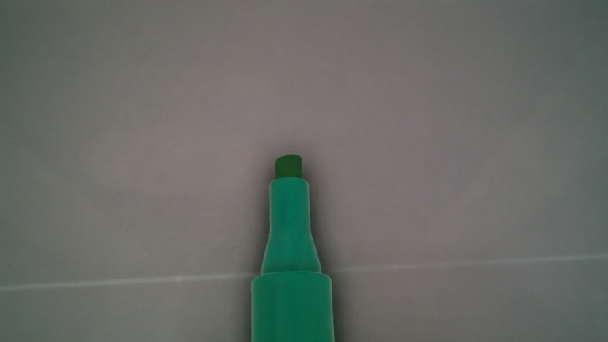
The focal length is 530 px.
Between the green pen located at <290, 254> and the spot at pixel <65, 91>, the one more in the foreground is the green pen located at <290, 254>.
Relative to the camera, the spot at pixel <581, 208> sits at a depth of 115 mm.
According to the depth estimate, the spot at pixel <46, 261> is 109 mm from the camera.
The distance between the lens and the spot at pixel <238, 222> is 113 mm.
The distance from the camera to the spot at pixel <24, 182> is 116 mm.
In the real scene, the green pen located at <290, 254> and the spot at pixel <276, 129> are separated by 34 mm, point to point.
